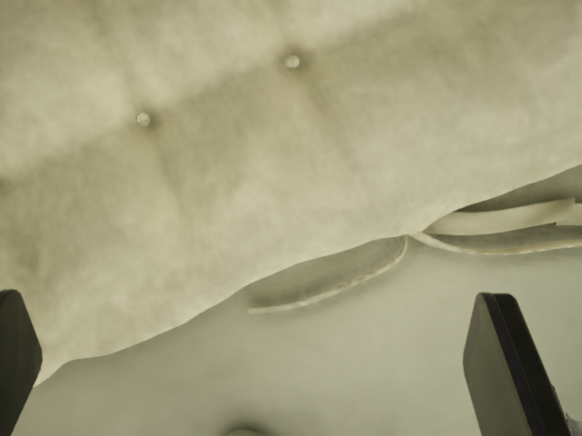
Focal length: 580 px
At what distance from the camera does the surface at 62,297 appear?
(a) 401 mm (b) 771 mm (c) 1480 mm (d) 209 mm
(d)
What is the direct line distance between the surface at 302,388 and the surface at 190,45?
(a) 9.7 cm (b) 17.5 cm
(b)
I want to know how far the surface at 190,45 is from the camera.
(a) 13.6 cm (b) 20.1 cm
(b)
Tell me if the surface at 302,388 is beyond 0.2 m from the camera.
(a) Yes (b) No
(a)
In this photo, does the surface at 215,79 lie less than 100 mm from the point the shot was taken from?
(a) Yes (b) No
(b)
